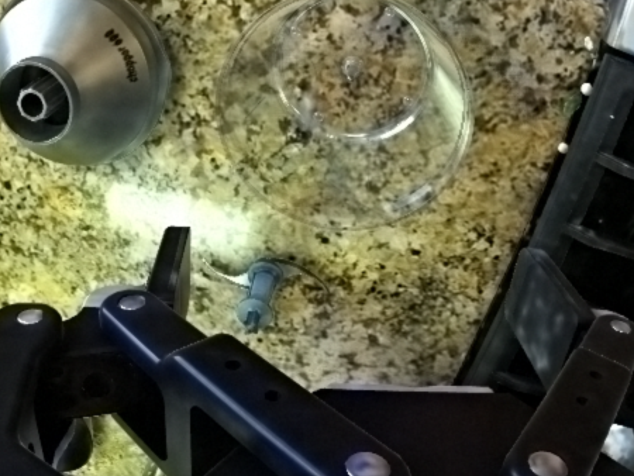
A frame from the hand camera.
Width-wise, the clear round container @ <336, 89> comes in at 13.6cm.
